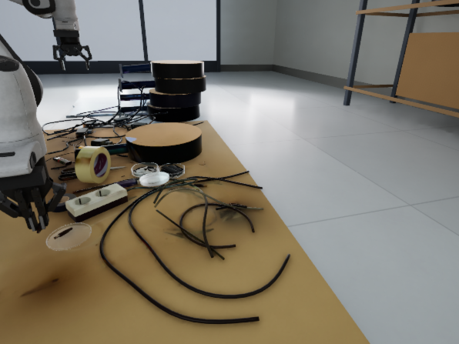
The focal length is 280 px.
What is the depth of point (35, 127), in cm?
49.7
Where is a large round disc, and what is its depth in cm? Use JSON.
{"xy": [167, 138], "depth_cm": 107.3}
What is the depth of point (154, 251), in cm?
60.7
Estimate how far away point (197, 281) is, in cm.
54.2
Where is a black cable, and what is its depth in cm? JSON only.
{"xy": [167, 310], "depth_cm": 47.5}
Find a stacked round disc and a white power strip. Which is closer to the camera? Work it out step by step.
Stacked round disc: pixel (194, 84), depth: about 153.3 cm
White power strip: pixel (79, 212), depth: about 69.7 cm
Depths: 69.7 < 153.3
Closer: white power strip
